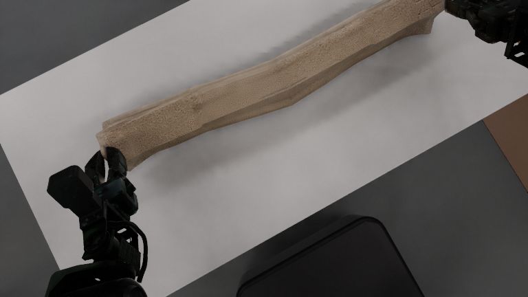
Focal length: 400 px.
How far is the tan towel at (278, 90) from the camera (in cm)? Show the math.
True size ≈ 11.1 cm
Edge pixels: (266, 61), (286, 107)
Size in the image = √((286 - 266)² + (107 - 61)²) = 50 px
Distance from the camera = focal length × true size / size in the image = 400 × 11.1 / 50 = 88.8 cm
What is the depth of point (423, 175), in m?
1.703
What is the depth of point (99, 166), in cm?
74.9
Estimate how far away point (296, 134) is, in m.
0.929
